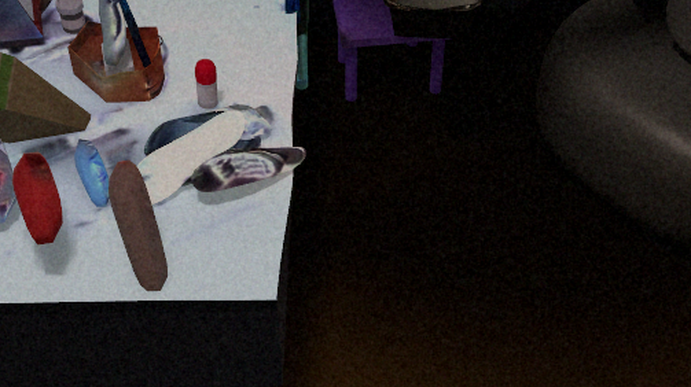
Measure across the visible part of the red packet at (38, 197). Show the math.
Actual size: about 5.4 cm
Endpoints: (18, 204), (57, 191)
Size in the image = sqrt((57 - 18)^2 + (204 - 191)^2) = 41 px
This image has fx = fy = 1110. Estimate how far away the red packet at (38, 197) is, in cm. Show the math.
Depth = focal length * actual size / size in the image = 1110 * 5.4 / 41 = 146.2 cm
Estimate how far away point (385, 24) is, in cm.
213.5
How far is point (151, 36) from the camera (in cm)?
187.2
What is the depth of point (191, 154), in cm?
169.1
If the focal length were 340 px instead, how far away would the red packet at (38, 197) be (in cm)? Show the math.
Depth = focal length * actual size / size in the image = 340 * 5.4 / 41 = 44.8 cm
